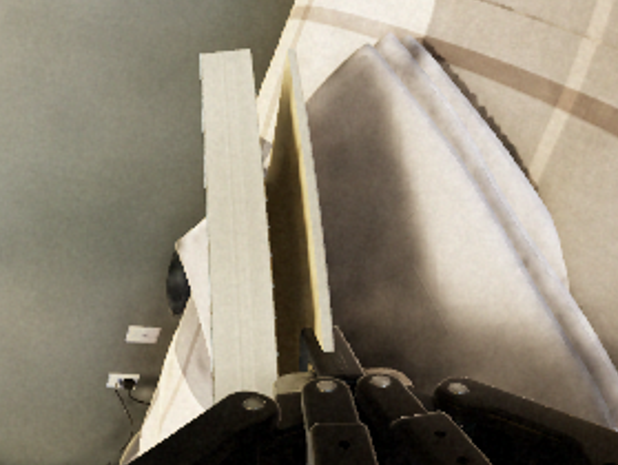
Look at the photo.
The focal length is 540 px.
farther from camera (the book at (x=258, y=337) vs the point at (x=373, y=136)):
The point at (x=373, y=136)
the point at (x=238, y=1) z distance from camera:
139.6cm
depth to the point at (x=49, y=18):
119.4cm
